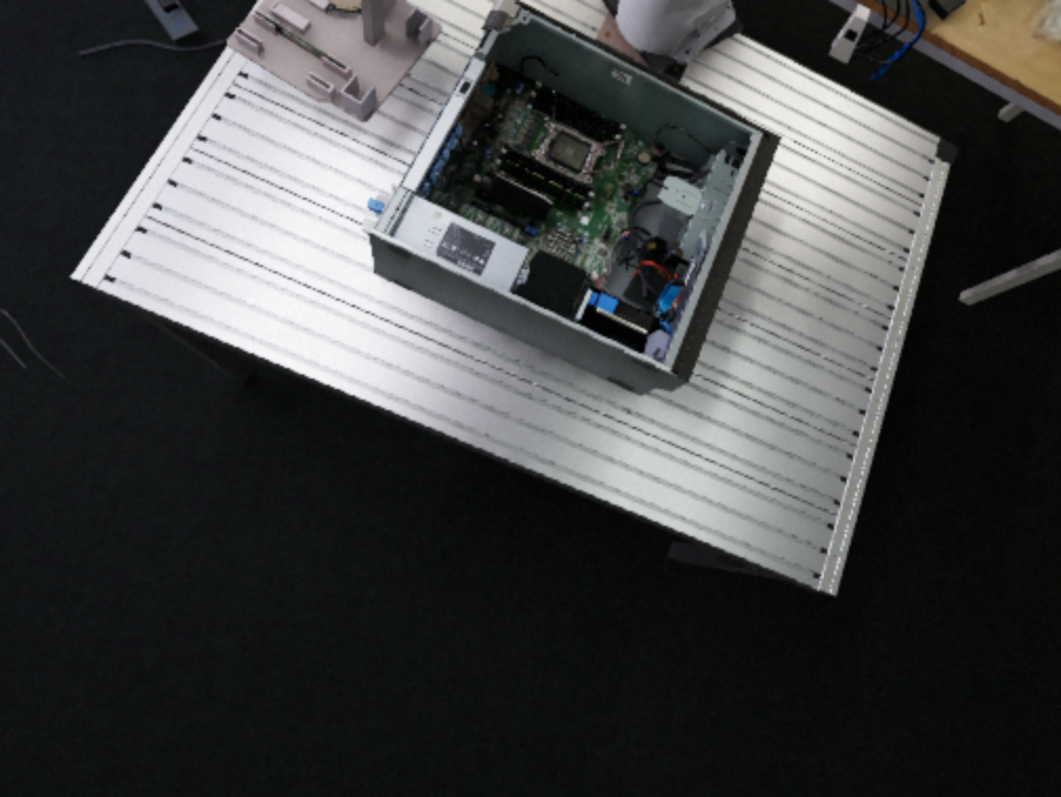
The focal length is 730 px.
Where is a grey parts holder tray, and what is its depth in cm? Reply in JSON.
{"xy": [370, 68], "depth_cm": 105.6}
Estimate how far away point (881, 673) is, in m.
1.933
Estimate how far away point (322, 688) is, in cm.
162.2
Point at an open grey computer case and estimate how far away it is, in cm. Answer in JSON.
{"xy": [431, 221], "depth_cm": 95.7}
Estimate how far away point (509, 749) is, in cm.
168.2
